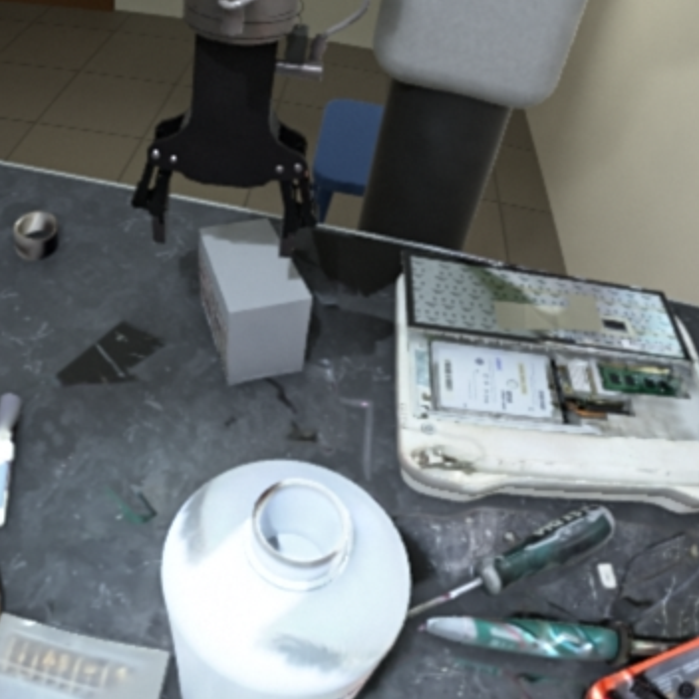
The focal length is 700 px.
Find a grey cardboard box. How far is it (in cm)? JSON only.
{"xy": [247, 328], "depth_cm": 46.4}
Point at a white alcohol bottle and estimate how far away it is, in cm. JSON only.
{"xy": [243, 584], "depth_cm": 20.0}
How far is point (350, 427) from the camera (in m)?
0.490
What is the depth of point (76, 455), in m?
0.424
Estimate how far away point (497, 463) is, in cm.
45.6
